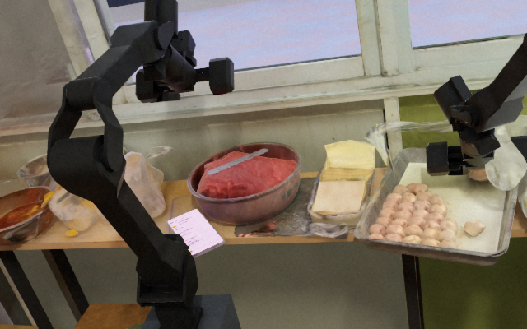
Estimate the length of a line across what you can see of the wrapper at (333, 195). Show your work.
True size ≈ 9.0 cm
Endpoints: (316, 196), (362, 195)
Size in the image = sqrt((362 - 316)^2 + (196 - 195)^2) = 46 px
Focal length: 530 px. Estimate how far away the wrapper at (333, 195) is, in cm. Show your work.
Distance = focal length * true size / size in the image = 530 * 9.0 / 46 = 103.7 cm
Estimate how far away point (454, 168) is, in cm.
98.1
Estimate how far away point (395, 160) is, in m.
1.121
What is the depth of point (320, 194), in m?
1.054
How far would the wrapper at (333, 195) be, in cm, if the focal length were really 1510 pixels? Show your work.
Distance = focal length * true size / size in the image = 1510 * 9.0 / 46 = 295.4 cm
